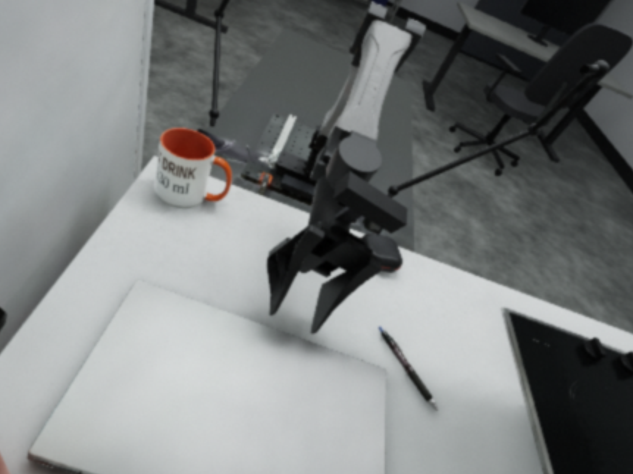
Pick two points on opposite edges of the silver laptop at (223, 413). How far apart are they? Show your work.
Real span ~ 35.5 cm
Opposite edges: (79, 368), (386, 465)
Apparent span = sqrt((386 - 79)**2 + (465 - 368)**2) = 322 px
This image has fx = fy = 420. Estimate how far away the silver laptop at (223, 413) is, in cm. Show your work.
Distance = focal length * real span / apparent span = 420 * 35.5 / 322 = 46.3 cm
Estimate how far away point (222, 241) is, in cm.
66.4
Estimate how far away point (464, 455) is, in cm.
54.5
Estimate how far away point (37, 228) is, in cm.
57.6
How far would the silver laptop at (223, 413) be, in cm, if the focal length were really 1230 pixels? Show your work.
Distance = focal length * real span / apparent span = 1230 * 35.5 / 322 = 135.6 cm
